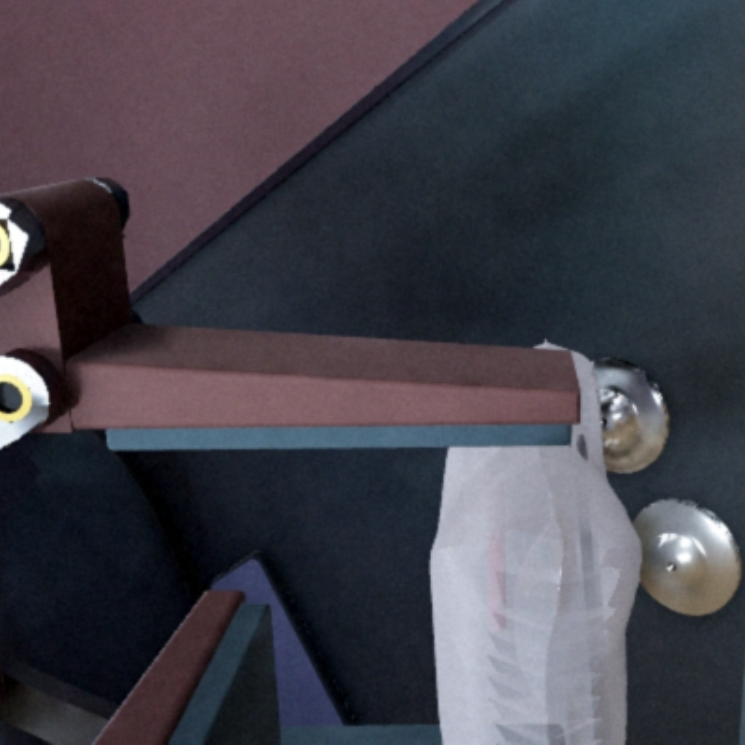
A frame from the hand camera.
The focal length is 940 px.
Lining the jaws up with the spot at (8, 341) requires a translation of 61mm to the left and 33mm up.
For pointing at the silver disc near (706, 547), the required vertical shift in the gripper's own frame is down.
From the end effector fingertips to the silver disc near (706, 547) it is 315mm.
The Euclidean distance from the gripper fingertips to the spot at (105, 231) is 78mm.
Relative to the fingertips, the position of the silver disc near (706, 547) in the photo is higher.
